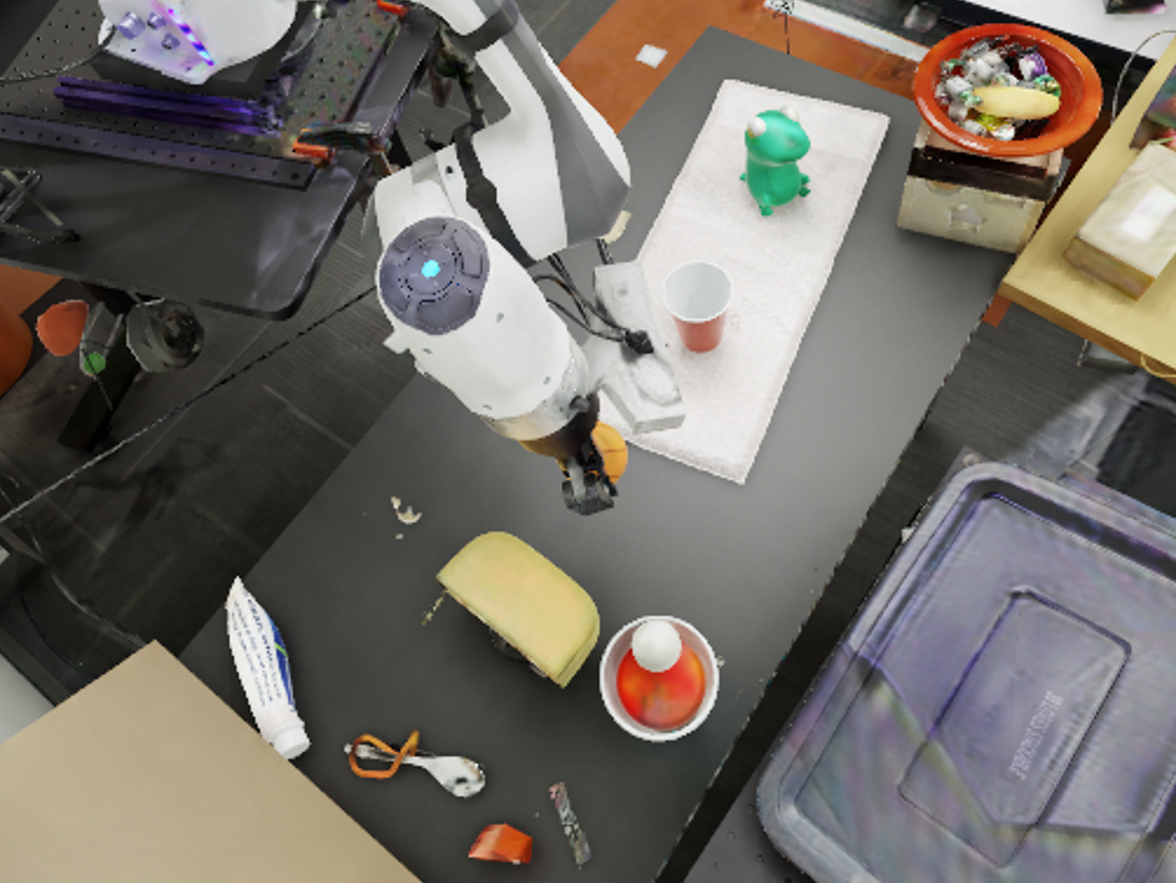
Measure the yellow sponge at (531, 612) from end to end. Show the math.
True size ≈ 15.1 cm
Edge pixels: (457, 553), (585, 655)
Size in pixels = √((585 - 457)² + (655 - 553)²) = 164 px
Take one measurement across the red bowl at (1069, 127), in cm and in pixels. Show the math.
True size ≈ 17.6 cm
Edge pixels: (913, 91), (1100, 91)
Size in pixels = 1100 - 913 = 187 px
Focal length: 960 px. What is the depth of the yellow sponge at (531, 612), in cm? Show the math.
Distance = focal length × true size / size in pixels = 960 × 15.1 / 164 = 88.4 cm
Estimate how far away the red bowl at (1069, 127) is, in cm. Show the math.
Distance = focal length × true size / size in pixels = 960 × 17.6 / 187 = 90.4 cm
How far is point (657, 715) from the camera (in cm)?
77.7
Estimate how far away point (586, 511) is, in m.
0.772
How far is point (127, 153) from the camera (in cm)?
106.1
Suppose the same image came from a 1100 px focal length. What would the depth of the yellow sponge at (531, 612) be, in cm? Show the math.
Distance = focal length × true size / size in pixels = 1100 × 15.1 / 164 = 101.3 cm
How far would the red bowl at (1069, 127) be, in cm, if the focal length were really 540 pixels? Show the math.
Distance = focal length × true size / size in pixels = 540 × 17.6 / 187 = 50.8 cm
